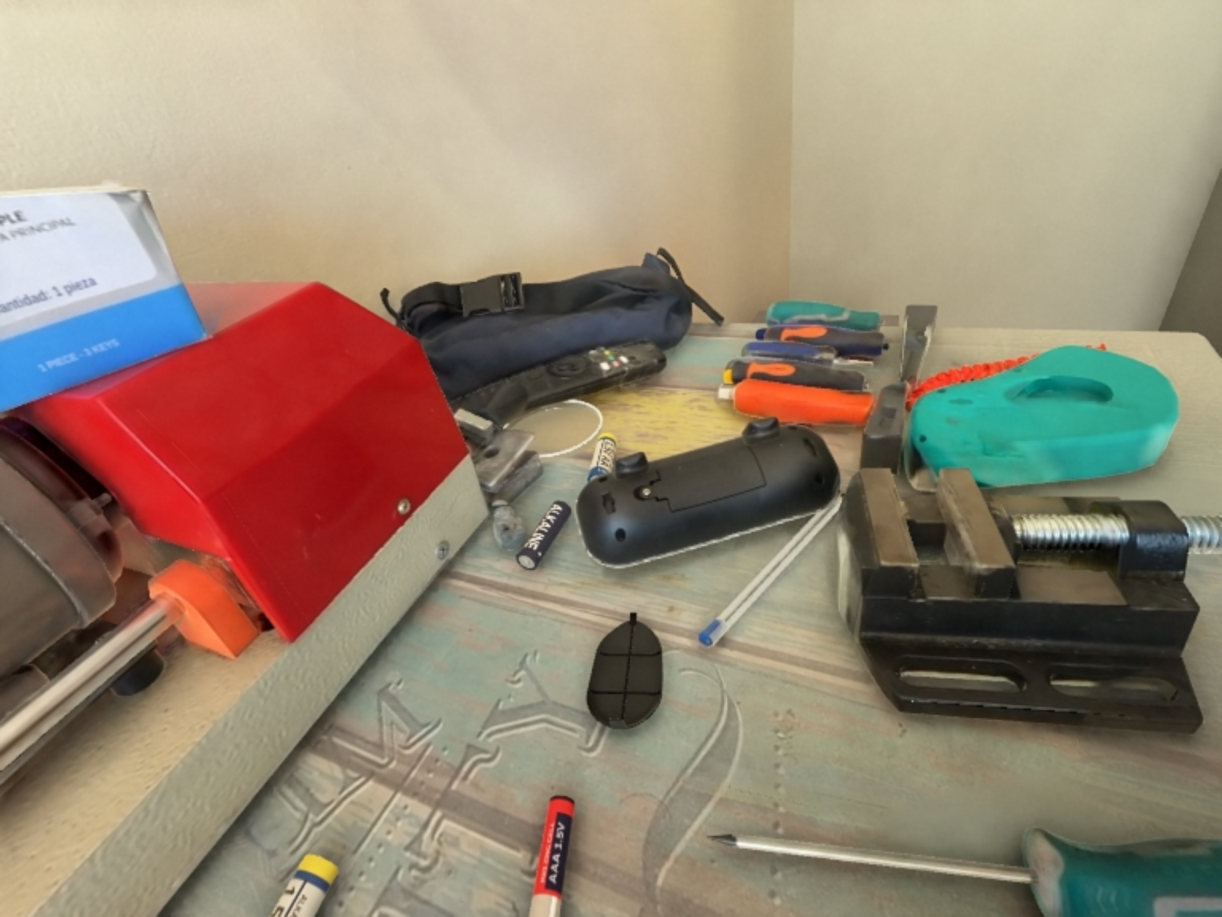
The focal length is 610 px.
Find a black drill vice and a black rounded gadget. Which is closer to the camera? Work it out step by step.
Black drill vice: pixel (1092, 599), depth ≈ 24.6 cm
Black rounded gadget: pixel (719, 510), depth ≈ 33.0 cm
Comparison: 24.6 < 33.0
Closer: black drill vice
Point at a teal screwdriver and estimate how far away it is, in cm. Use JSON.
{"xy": [1078, 882], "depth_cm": 18.1}
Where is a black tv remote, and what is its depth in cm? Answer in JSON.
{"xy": [629, 362], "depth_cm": 49.6}
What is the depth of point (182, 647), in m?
0.276
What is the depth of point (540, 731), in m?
0.273
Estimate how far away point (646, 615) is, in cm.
31.7
